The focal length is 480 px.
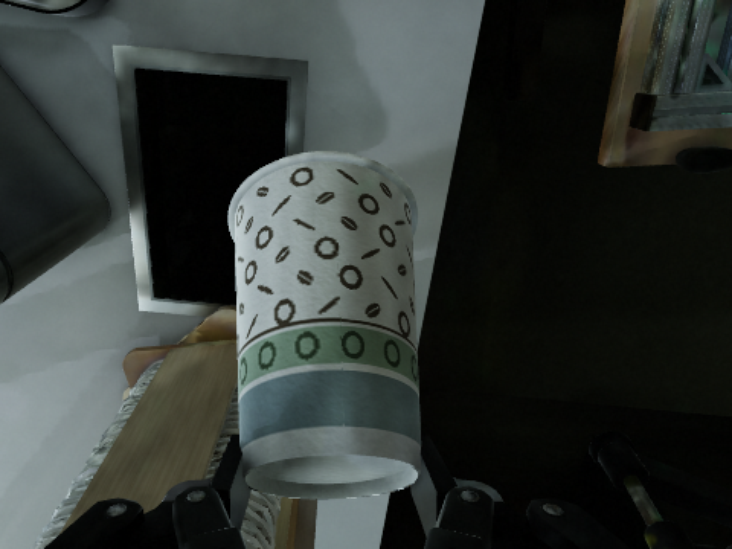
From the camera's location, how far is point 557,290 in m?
1.543

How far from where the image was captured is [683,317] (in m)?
1.597

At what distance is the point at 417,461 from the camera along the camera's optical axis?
0.151m

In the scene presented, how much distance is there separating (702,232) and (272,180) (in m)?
1.631

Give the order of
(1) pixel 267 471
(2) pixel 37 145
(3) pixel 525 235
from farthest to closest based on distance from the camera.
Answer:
(3) pixel 525 235 → (2) pixel 37 145 → (1) pixel 267 471

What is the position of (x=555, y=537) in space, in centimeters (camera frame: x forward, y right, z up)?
(11.4, 4.3, -6.0)

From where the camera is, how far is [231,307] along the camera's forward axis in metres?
0.553

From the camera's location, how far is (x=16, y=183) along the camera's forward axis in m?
0.386

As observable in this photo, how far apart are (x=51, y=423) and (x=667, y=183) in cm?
155.7

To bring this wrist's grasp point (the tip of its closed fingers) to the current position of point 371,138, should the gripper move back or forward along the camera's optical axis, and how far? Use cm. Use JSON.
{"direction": "forward", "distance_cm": 31.0}

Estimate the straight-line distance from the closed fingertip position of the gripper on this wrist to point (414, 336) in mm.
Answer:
53

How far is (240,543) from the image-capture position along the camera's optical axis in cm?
9.7

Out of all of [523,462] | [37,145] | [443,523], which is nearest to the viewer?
[443,523]

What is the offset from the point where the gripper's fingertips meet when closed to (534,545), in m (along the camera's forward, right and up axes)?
(-0.055, 0.053, 0.001)

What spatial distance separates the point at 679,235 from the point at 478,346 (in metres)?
0.656

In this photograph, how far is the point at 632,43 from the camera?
0.558 meters

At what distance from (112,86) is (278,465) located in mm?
445

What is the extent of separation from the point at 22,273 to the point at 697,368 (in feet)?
6.281

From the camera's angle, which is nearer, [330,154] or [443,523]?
[443,523]

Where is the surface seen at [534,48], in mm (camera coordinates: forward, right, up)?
(1134, 379, 516)

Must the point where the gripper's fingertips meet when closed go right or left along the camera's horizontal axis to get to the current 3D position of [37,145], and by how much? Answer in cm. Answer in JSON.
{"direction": "left", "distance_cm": 30.2}

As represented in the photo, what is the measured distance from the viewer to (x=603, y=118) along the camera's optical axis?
1331 mm

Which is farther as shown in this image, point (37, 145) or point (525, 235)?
point (525, 235)

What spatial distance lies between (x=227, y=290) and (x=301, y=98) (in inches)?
10.01

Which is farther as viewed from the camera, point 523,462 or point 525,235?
point 523,462

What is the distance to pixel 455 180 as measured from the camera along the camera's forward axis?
138.5 cm

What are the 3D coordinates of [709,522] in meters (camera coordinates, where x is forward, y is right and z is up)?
(1.418, 0.939, -0.683)
